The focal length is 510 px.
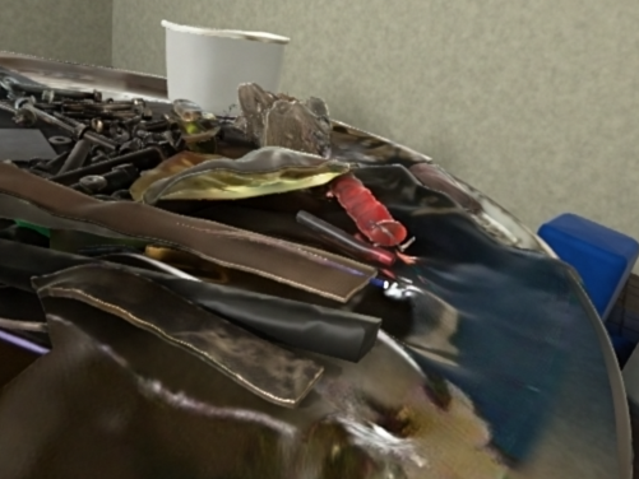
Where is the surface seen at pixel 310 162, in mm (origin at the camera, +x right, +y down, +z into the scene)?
(-4, -43, 277)

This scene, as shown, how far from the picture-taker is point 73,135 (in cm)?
33.5

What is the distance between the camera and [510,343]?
0.213 m

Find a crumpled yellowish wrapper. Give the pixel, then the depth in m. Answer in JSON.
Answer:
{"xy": [223, 178], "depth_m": 0.288}

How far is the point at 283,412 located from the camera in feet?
0.485

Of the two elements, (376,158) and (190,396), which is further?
(376,158)

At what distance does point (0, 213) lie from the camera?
202 mm

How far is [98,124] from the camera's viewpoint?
14.22 inches

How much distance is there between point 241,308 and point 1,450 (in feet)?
0.235

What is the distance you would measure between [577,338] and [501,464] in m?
0.099

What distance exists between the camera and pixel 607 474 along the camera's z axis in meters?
0.148

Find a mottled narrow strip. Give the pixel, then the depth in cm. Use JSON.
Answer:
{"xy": [259, 359], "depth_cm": 15.4}

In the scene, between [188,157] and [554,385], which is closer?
[554,385]

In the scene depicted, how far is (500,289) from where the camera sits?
25.7 cm

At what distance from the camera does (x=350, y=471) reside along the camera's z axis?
13.4 centimetres

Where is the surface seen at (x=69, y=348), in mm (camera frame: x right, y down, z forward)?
(-73, 31, 152)

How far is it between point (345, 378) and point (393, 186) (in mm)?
201

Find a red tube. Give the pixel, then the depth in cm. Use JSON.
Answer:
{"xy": [380, 228], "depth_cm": 22.8}

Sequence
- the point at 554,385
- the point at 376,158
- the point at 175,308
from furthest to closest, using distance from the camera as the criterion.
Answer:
1. the point at 376,158
2. the point at 554,385
3. the point at 175,308

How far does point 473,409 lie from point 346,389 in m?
0.042
